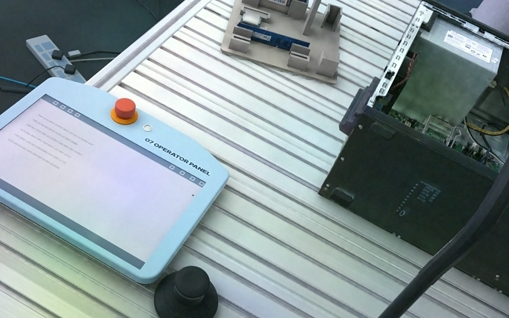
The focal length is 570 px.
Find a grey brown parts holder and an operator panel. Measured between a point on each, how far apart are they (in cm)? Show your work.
Grey brown parts holder: at (322, 52), depth ≈ 101.1 cm
Operator panel: at (125, 171), depth ≈ 74.6 cm
Offset in the image plane ≈ 35.6 cm
Depth offset = 101.1 - 74.6 = 26.5 cm
Total distance = √(offset in the image plane² + depth offset²) = √(35.6² + 26.5²) = 44.4 cm
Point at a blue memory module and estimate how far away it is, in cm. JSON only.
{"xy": [286, 40], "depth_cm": 102.7}
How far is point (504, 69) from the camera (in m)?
0.976
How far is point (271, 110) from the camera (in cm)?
94.0
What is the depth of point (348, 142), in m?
0.758
